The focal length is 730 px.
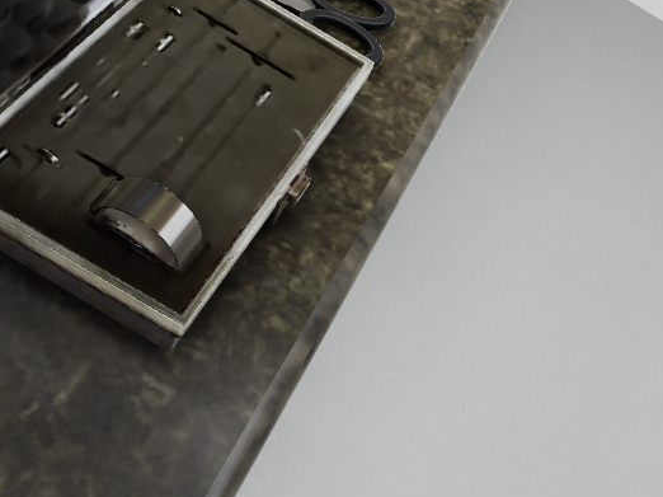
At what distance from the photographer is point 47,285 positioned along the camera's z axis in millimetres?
358

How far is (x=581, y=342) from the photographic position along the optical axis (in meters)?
1.560

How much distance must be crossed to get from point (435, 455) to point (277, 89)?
1068mm

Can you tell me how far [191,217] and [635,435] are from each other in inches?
54.79

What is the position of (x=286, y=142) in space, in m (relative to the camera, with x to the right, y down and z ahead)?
(-0.024, -0.057, 0.395)

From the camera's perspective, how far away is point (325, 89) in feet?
1.384

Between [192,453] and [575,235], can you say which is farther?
[575,235]

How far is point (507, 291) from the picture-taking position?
1.572m

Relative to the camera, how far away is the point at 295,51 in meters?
0.430

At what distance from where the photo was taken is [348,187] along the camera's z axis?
43.6 cm

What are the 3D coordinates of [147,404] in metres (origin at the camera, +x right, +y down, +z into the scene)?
(-0.085, 0.072, 0.343)

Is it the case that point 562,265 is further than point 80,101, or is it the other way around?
point 562,265

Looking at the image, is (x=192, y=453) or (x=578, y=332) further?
(x=578, y=332)

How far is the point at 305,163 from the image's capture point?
1.290 ft

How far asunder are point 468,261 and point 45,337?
1.310 metres

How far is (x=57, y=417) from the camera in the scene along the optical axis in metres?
0.330

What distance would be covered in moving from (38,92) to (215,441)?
0.190m
